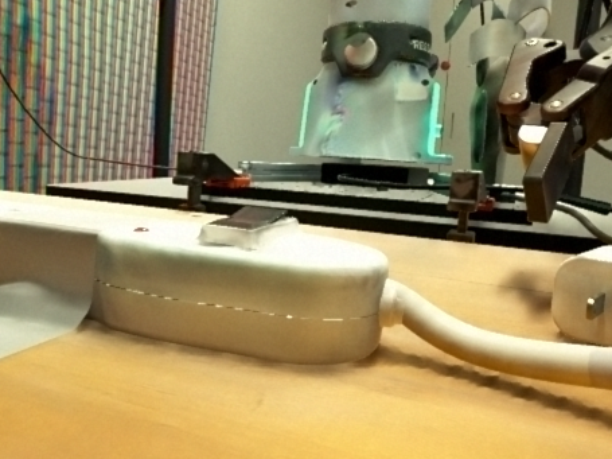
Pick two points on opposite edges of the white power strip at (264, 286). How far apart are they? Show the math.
Real span ≈ 8.7 cm
Opposite edges: (95, 258), (403, 309)
Span in the image = √((403 - 95)² + (309 - 258)²) = 312 px
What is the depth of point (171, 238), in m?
0.167
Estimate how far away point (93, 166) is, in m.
1.419
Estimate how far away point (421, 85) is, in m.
0.614
